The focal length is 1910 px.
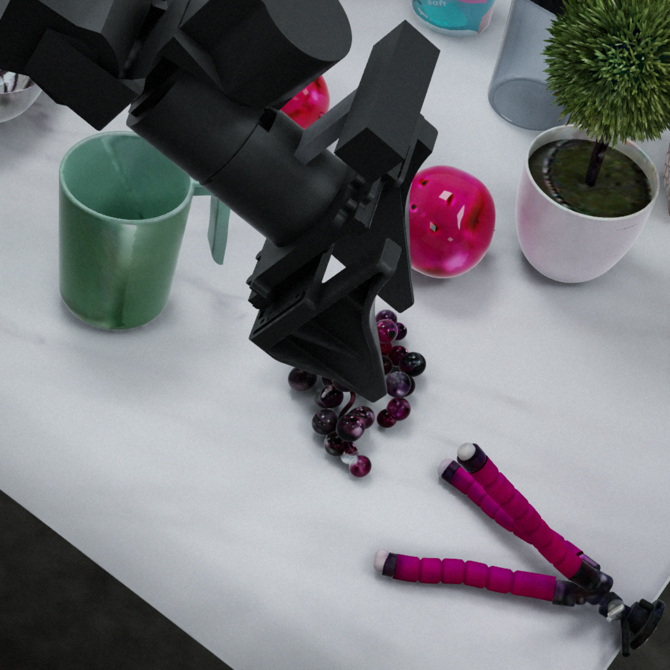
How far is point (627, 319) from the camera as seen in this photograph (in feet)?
4.511

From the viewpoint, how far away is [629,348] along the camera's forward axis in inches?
53.37

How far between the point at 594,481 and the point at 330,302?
35.6 centimetres

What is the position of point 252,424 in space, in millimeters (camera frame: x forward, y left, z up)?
(1251, 54, -59)

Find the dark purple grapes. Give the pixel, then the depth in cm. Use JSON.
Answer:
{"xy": [364, 419], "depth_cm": 123.9}

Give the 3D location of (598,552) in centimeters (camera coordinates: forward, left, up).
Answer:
(122.5, -16.9, -14.0)

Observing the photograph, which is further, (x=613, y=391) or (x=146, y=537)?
(x=613, y=391)

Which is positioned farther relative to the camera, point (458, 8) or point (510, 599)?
point (458, 8)

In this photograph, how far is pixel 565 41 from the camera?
1259 mm

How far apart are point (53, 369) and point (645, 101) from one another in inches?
16.76

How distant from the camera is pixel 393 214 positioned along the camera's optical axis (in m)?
1.057

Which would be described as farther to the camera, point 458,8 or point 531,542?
point 458,8

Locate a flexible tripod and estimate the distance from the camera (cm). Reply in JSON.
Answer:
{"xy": [475, 465], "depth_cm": 111.0}

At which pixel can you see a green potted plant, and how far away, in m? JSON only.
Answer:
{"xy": [600, 218], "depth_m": 1.316}

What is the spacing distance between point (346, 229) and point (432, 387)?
13.61 inches

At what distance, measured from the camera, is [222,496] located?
3.957ft

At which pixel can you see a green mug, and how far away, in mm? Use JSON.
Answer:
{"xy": [103, 190], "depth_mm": 1285}

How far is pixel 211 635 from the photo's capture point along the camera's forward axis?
116.6 centimetres

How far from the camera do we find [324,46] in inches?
36.44

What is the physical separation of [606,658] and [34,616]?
37.03 inches

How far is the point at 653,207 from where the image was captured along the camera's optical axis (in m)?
1.463
